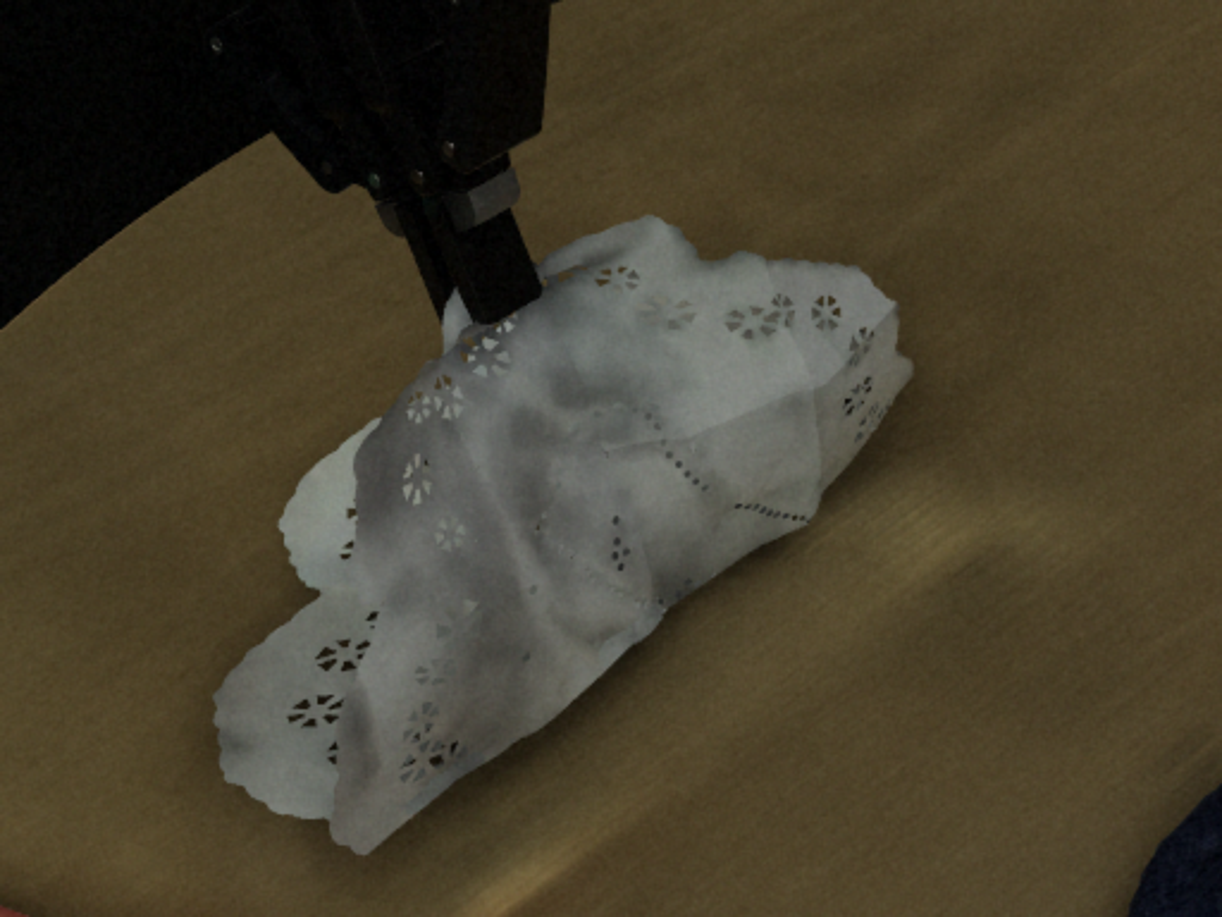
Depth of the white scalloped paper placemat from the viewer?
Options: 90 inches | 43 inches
43 inches

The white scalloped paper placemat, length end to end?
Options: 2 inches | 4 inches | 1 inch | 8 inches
8 inches

